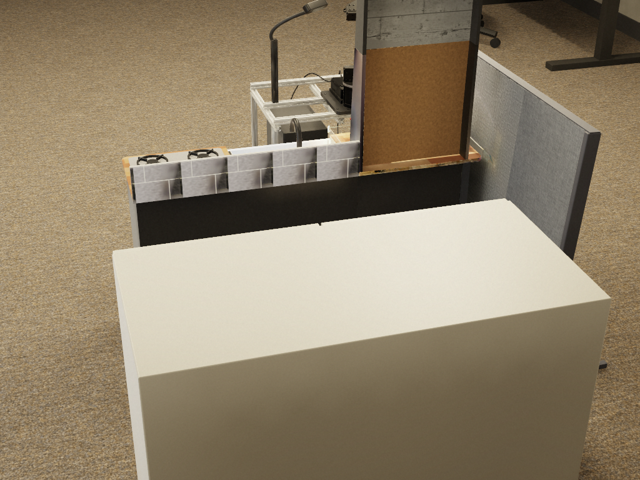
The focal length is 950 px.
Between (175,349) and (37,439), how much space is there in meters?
1.05

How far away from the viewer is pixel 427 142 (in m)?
2.81

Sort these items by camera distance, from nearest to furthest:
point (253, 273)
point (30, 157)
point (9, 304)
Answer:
point (253, 273), point (9, 304), point (30, 157)

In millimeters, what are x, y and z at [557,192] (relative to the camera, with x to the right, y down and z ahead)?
(637, -126, 2540)

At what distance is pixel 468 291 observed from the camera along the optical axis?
5.997 ft

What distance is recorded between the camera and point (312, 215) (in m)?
2.78

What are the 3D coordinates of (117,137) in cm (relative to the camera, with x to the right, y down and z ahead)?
(-91.4, -46.5, 428.7)

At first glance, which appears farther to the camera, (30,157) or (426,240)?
(30,157)

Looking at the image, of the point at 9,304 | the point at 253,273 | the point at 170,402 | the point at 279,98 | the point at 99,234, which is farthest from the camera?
the point at 279,98

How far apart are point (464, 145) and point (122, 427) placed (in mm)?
1268

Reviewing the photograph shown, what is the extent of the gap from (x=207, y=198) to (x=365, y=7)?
0.68 m

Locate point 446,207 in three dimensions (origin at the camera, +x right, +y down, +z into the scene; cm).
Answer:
(28.6, -7.3, 214.3)

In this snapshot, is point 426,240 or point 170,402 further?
point 426,240

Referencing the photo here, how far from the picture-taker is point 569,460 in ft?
6.56

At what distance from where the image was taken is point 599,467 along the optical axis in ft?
8.00

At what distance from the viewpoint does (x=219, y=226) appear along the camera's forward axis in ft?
8.88

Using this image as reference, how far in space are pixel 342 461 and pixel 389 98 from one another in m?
1.23

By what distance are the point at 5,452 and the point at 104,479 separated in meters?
0.29

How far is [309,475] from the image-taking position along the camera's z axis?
180.5 centimetres

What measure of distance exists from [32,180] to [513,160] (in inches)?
81.74

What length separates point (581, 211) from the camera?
8.175 ft

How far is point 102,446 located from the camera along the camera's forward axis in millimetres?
2495

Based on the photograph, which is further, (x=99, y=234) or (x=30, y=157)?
(x=30, y=157)
